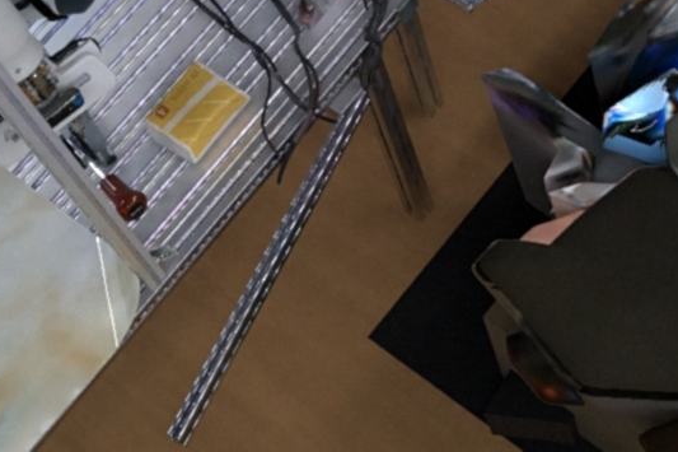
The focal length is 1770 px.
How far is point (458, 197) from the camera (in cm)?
326.8
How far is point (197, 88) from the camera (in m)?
2.522
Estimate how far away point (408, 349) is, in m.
3.136
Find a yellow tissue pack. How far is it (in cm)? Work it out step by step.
Position in the image: (199, 115)
Opposite edges: (165, 147), (224, 77)
Apparent span = √((224 − 165)² + (147 − 77)²) = 92 px
Physical span ≈ 13.1 cm
Depth = focal length × physical span / apparent span = 1770 × 13.1 / 92 = 252.0 cm
